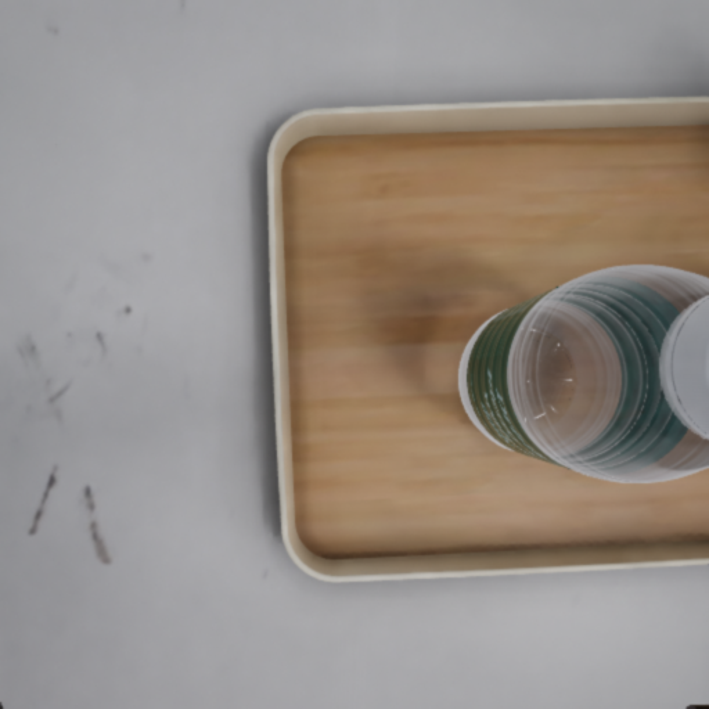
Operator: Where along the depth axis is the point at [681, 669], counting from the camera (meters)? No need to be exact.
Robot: The point at [681, 669] has a depth from the camera of 0.33 meters.
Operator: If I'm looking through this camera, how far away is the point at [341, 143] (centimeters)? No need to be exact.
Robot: The z-distance from the camera to the point at [341, 143] is 33 centimeters.
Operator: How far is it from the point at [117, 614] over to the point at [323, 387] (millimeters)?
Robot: The segment joining the point at [117, 614] and the point at [323, 387] has a length of 127 millimeters.
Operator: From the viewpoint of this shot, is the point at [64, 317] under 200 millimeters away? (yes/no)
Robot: No
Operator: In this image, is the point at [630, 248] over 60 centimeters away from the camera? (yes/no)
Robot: No
